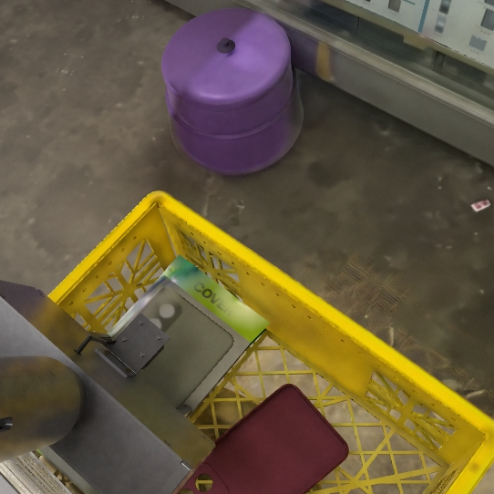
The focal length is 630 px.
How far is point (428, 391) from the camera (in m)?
0.420
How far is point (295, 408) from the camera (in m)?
0.533
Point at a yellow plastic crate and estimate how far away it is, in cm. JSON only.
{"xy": [306, 315], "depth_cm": 47.1}
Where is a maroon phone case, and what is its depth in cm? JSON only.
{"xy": [246, 491], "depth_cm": 51.0}
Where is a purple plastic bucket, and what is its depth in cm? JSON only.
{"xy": [212, 67], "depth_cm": 131.2}
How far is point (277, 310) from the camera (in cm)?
50.9
